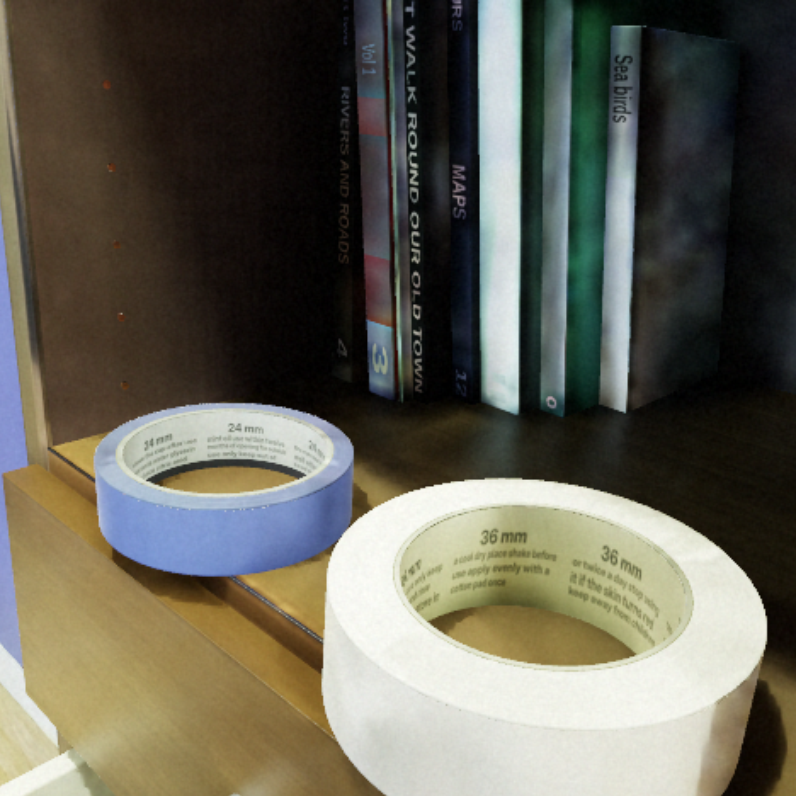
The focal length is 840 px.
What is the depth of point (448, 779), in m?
0.19
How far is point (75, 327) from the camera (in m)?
0.36
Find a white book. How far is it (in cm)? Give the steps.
Pixel: (509, 238)
Edges: (479, 207), (542, 207)
Apparent size = 542 - 479 = 63 px
True size ≈ 3.1 cm
Distance = focal length × true size / apparent size = 840 × 3.1 / 63 = 41.3 cm
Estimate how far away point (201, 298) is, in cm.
40.1
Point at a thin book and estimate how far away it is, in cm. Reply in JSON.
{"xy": [380, 165], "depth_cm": 41.2}
